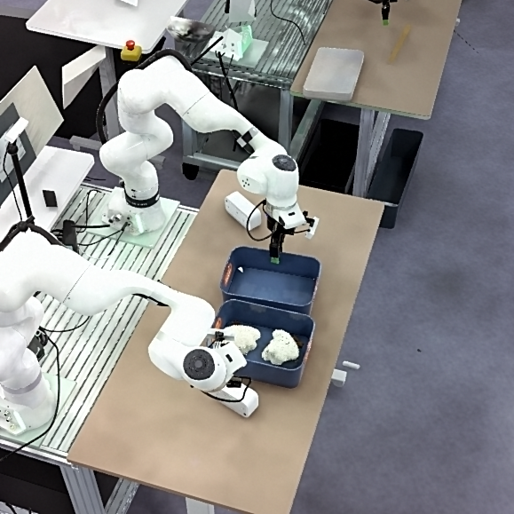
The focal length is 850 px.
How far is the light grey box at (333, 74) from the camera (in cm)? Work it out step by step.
True span ~ 21.4 cm
Edges: (310, 67), (356, 81)
Span in the image = sqrt((356 - 310)**2 + (81 - 67)**2) = 48 px
Depth = focal length * true span / span in the image = 850 * 21.4 / 48 = 379.0 cm
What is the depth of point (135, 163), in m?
2.71
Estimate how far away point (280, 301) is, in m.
2.55
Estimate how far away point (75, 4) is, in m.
3.92
